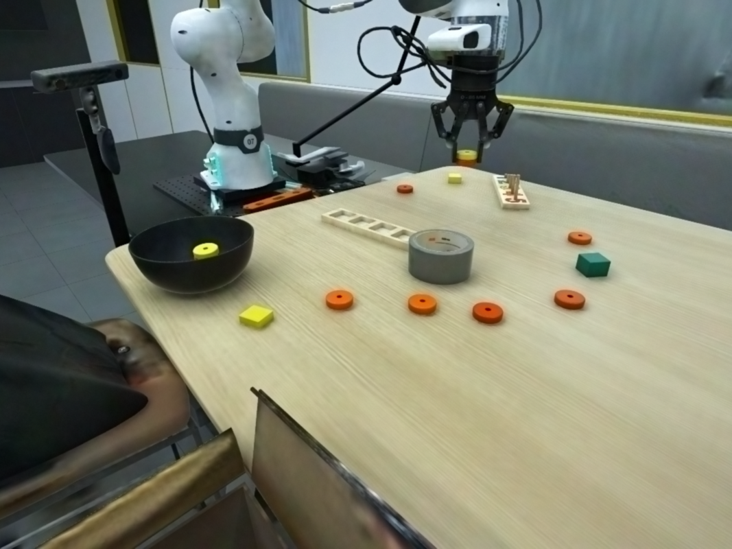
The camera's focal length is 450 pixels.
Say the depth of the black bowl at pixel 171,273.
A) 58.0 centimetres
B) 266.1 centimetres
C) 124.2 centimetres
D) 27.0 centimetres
A
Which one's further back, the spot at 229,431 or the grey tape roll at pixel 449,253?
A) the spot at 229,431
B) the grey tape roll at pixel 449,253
B
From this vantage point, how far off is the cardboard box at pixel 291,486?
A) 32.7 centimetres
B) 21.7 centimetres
A
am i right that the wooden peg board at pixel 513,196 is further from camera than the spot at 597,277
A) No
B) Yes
B
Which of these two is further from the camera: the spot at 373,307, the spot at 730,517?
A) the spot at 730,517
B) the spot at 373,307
B
